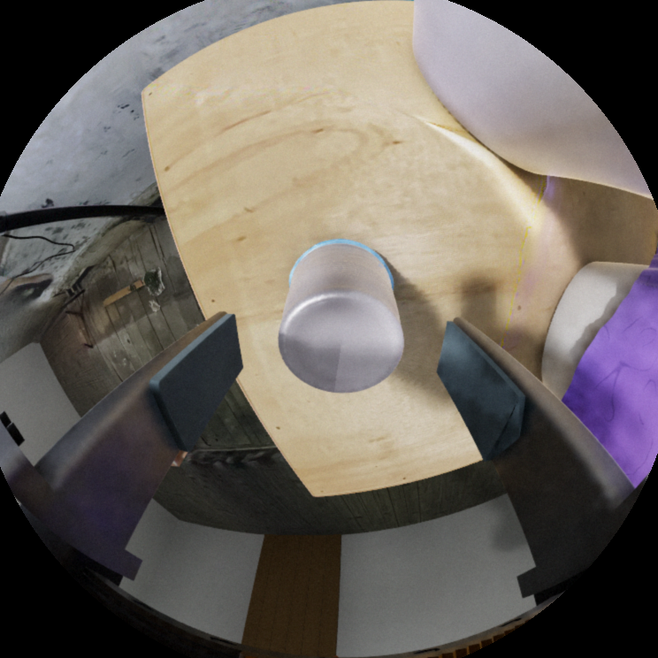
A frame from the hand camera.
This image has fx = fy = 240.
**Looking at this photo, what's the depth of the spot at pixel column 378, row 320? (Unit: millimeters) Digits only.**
81

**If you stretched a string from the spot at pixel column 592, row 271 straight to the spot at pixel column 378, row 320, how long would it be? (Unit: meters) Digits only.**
0.266

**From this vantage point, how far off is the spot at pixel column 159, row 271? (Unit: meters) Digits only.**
0.922

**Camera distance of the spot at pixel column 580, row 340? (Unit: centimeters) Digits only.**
13.4

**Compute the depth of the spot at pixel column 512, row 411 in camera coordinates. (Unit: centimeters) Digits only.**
3.8

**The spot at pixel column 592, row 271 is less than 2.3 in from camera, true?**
No

